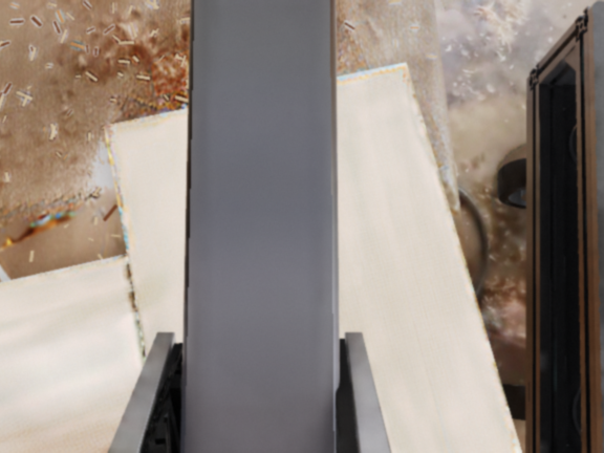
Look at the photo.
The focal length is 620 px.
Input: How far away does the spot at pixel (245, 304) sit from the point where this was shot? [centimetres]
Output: 11.9
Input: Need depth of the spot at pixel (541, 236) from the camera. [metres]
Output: 0.724
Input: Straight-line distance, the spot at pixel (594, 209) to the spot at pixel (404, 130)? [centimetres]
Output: 39.3
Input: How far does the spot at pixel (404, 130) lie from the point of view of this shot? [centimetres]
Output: 28.6
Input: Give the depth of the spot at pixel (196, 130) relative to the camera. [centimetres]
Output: 12.4
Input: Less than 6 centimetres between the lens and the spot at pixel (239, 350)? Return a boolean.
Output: false
